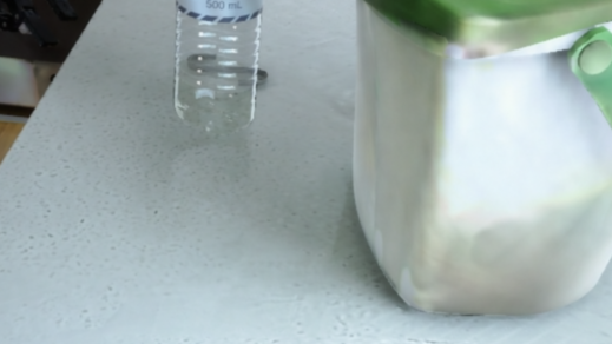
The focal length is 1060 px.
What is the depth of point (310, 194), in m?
0.752
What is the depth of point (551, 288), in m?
0.641
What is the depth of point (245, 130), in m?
0.821
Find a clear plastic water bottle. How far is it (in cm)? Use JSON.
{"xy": [221, 75], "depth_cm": 77.4}
